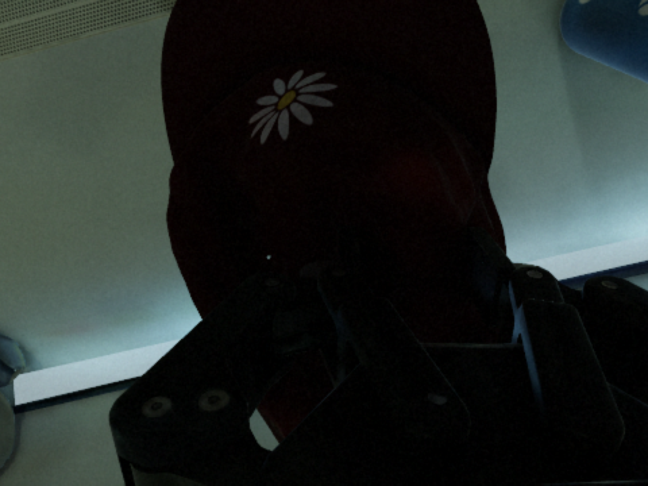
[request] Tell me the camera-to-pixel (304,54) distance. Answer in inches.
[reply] About 8.6 in
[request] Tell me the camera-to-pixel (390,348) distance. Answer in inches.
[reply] About 3.4 in
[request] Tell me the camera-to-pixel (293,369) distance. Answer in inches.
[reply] About 6.0 in
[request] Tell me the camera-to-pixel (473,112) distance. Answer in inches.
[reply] About 8.6 in
